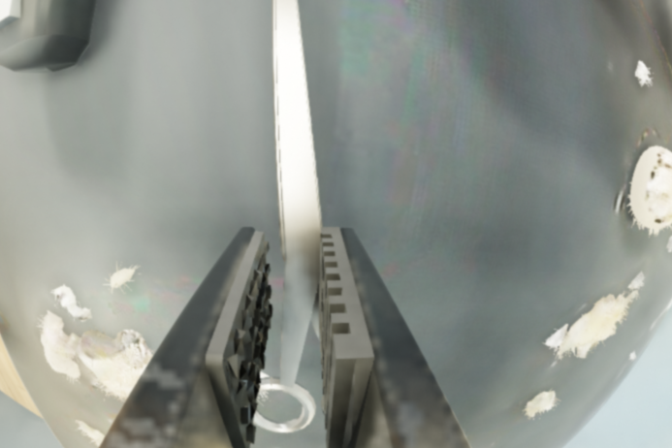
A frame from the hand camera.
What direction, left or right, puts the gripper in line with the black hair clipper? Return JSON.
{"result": "left"}
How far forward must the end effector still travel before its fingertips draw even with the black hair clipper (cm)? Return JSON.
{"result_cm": 0.7}
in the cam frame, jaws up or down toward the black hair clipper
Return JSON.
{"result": "up"}
